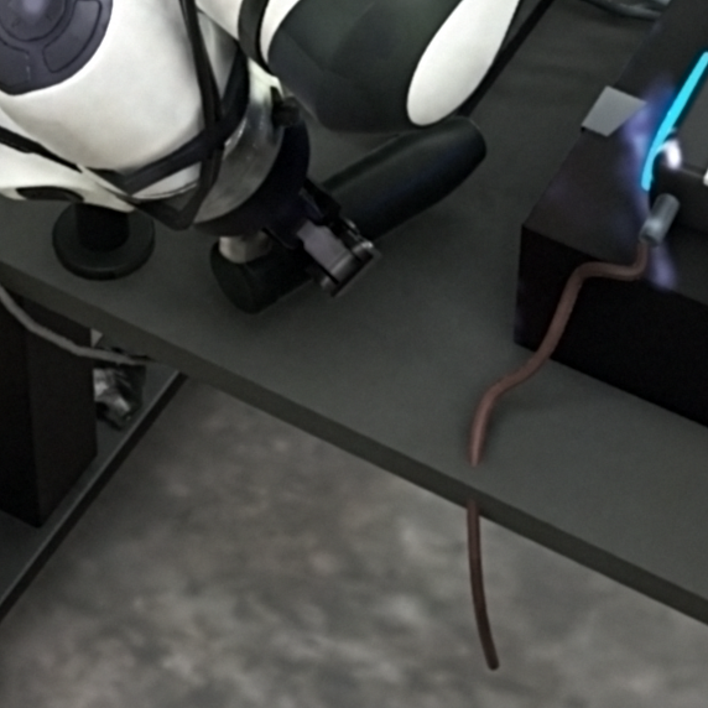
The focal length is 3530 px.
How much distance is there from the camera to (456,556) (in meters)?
2.677

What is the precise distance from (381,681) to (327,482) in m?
0.183

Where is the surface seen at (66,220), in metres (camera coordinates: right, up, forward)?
(-0.142, 0.066, 1.748)

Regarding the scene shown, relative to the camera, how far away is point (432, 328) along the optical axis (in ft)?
5.647

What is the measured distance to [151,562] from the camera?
8.749ft

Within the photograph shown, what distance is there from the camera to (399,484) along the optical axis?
8.907 feet

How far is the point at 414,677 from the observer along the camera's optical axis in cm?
261.2

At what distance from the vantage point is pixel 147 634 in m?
2.629

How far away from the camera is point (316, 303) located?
5.676 feet

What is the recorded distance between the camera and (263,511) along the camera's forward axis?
269.7 centimetres

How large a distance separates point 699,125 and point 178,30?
30.7 centimetres

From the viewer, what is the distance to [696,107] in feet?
5.350

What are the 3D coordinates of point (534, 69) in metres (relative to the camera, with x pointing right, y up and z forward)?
(0.093, 0.147, 1.822)

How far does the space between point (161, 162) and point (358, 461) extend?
50.12 inches

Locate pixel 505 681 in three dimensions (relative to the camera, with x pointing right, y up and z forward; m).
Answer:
(0.112, -0.242, 2.612)

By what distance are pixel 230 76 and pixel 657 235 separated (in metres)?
0.234
